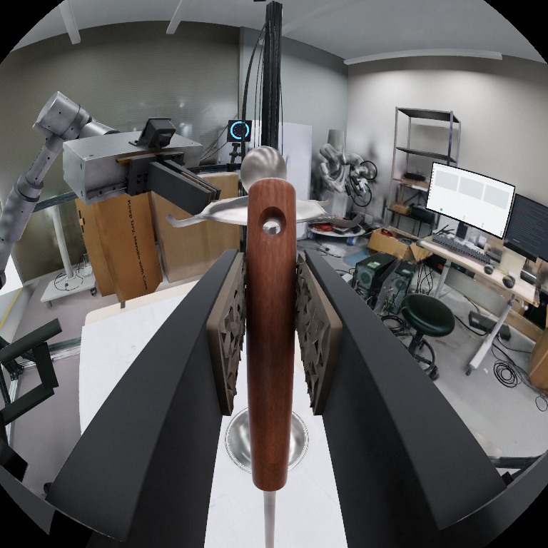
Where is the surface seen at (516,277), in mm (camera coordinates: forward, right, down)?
(871, 1422, 23)

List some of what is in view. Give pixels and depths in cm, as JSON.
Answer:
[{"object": "black stool", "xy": [431, 323], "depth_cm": 91.9}, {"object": "wooden-handled utensil", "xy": [265, 196], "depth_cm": 7.1}]

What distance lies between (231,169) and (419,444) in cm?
144.1

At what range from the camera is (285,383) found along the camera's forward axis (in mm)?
74

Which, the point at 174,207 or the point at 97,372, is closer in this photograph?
the point at 97,372

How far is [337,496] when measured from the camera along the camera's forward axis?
0.251 meters

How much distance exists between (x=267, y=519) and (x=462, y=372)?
5.553ft

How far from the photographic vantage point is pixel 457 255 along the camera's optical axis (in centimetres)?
112.8

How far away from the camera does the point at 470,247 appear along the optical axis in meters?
1.205

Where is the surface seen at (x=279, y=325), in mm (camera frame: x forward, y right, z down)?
(72, 2, 16)

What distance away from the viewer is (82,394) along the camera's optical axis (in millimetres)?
371

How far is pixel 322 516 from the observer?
8.79 inches

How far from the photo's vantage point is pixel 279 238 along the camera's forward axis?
0.233ft

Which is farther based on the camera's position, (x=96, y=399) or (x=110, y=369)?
(x=110, y=369)

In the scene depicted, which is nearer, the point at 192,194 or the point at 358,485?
the point at 358,485

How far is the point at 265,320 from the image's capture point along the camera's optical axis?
7.1 centimetres

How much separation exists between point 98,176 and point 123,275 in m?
1.541

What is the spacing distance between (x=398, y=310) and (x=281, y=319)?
1.839 m
